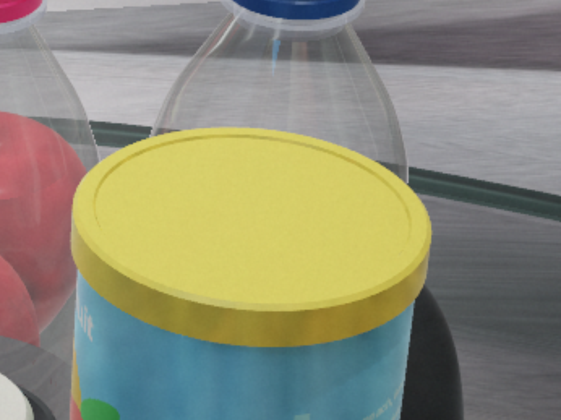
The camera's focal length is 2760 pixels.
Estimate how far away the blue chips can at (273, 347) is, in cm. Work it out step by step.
Actual size ≈ 6.6 cm
Edges: (73, 342), (408, 352)
Size in the image = √((408 − 73)² + (352 − 342)²) = 335 px
Depth = focal length × actual size ÷ size in the image = 2760 × 6.6 ÷ 335 = 54.4 cm
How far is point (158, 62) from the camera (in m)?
1.87
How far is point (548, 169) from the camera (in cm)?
175.6
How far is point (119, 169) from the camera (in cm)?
55.9
